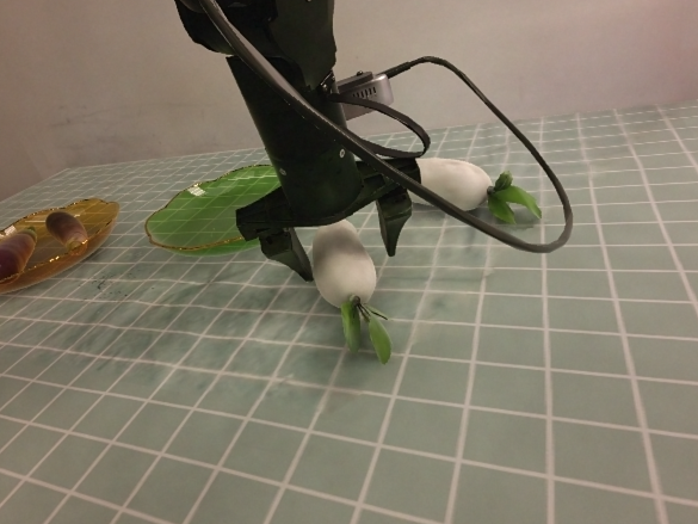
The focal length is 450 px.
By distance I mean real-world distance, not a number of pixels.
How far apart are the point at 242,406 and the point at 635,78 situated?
0.70 meters

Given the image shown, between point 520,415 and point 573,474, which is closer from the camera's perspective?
point 573,474

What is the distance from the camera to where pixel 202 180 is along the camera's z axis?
0.81 m

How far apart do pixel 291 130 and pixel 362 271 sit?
0.14 metres

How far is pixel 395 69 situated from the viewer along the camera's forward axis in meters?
0.37

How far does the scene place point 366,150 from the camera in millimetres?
149

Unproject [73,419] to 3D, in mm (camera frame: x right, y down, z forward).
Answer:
(-220, 126, 347)

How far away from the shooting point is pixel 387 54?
0.77 meters

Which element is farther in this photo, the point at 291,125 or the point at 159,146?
the point at 159,146

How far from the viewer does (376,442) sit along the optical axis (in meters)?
0.28

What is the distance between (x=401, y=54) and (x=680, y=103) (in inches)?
15.86

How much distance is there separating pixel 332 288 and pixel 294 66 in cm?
18.0

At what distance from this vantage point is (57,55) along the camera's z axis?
38.64 inches

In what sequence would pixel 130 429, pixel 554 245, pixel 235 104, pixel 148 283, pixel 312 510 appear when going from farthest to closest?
1. pixel 235 104
2. pixel 148 283
3. pixel 130 429
4. pixel 312 510
5. pixel 554 245

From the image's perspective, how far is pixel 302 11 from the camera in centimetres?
22.8

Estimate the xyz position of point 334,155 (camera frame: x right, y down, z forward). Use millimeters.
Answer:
(-10, -69, 299)

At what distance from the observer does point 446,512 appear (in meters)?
0.23
